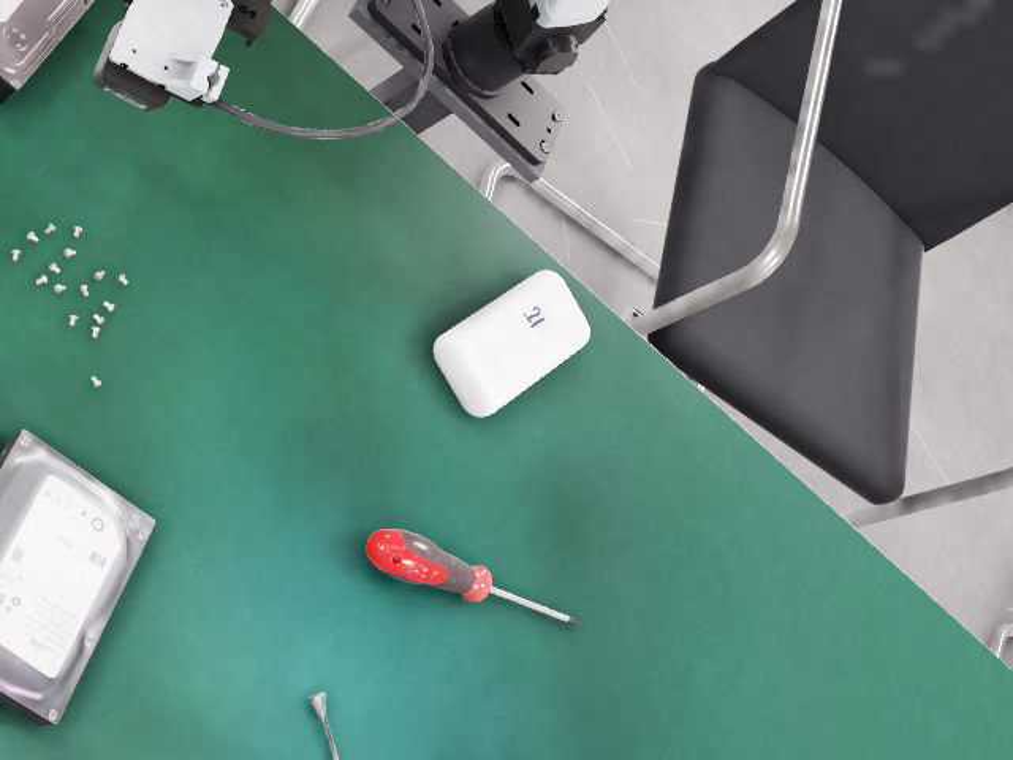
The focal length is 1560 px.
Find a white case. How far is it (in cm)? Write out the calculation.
Pixel: (475, 352)
Opposite edges: (487, 305), (537, 379)
Size in pixels = √((537 - 487)² + (379 - 305)²) = 89 px
True size ≈ 7.0 cm
Depth = focal length · true size / size in pixels = 1560 · 7.0 / 89 = 122.7 cm
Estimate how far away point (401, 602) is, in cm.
110.4
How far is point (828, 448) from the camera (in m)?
1.983
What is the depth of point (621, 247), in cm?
250.3
